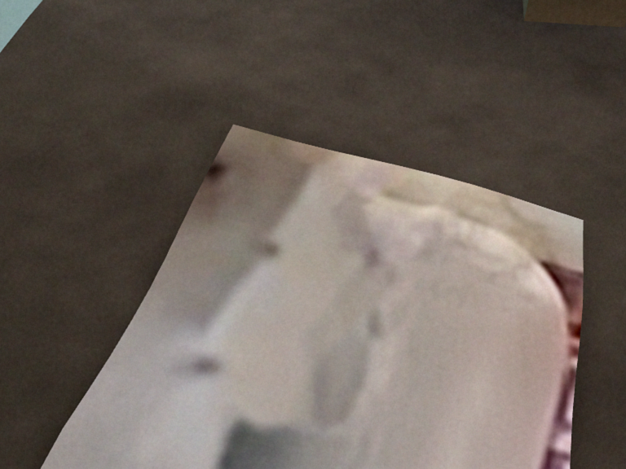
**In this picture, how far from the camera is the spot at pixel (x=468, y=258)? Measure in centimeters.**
34.0 centimeters

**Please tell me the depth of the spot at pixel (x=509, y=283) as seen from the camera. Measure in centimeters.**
33.1 centimeters

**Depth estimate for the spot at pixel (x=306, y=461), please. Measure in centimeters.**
29.0 centimeters

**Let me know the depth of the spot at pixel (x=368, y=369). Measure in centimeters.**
31.1 centimeters

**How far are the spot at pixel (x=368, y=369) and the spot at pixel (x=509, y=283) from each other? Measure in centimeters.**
7.3 centimeters

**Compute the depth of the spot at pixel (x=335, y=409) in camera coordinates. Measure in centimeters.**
30.1 centimeters

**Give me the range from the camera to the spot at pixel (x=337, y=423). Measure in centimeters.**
29.8 centimeters

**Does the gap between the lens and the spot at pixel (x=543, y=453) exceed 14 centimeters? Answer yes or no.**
yes

